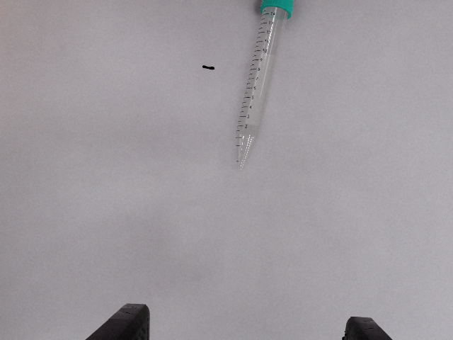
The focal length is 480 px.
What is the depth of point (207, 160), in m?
0.317
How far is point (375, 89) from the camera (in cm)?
31.9
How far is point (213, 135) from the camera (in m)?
0.319
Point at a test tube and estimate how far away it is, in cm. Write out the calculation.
Pixel: (268, 55)
Endpoints: (239, 172), (276, 7)
Size in the image = sqrt((276 - 239)^2 + (172 - 7)^2) = 169 px
Physical size ≈ 10.8 cm
Depth = focal length * physical size / size in the image = 480 * 10.8 / 169 = 30.7 cm
